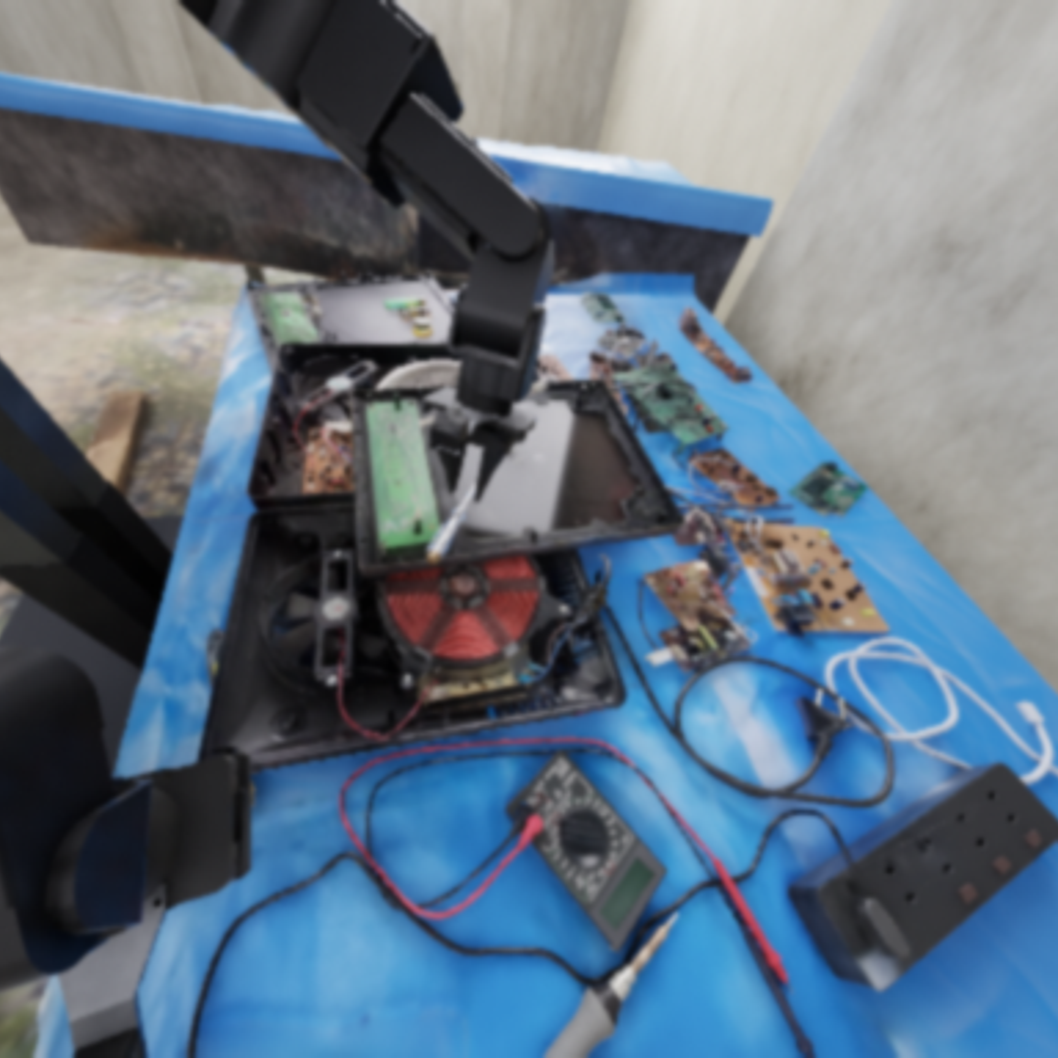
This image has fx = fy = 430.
<question>the black multimeter near (602, 874), width</question>
<answer>around 7.1 centimetres</answer>
<question>Of the black multimeter near (602, 874) and the tan circuit board near (814, 588), which has the smaller depth?</question>
<answer>the black multimeter</answer>
<question>Work out how far the black casing near (613, 494) is from the camera's viewpoint.</question>
<answer>around 54.3 centimetres</answer>
